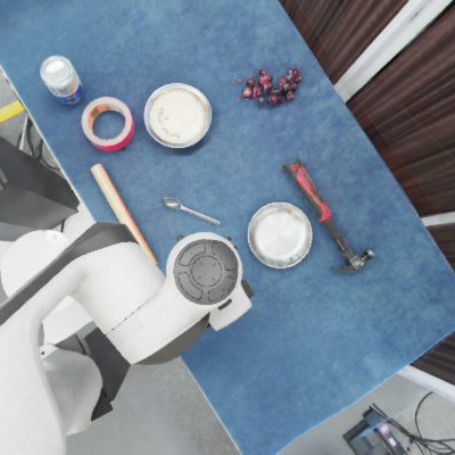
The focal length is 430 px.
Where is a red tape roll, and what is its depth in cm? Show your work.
Location: (125, 134)
Edges: (91, 141), (126, 105)
Apparent size = √((126 − 91)² + (141 − 105)²) = 50 px
Physical size ≈ 10.1 cm
Distance from the camera = focal length × physical size ÷ apparent size = 430 × 10.1 ÷ 50 = 86.9 cm
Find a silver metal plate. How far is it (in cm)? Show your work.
Location: (266, 239)
Edges: (279, 202), (279, 268)
Apparent size = 268 − 202 = 66 px
Physical size ≈ 13.9 cm
Distance from the camera = focal length × physical size ÷ apparent size = 430 × 13.9 ÷ 66 = 90.6 cm
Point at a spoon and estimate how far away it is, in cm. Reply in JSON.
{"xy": [170, 205], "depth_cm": 91.0}
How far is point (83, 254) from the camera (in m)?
0.46
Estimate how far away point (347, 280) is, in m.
0.93
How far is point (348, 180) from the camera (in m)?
0.94
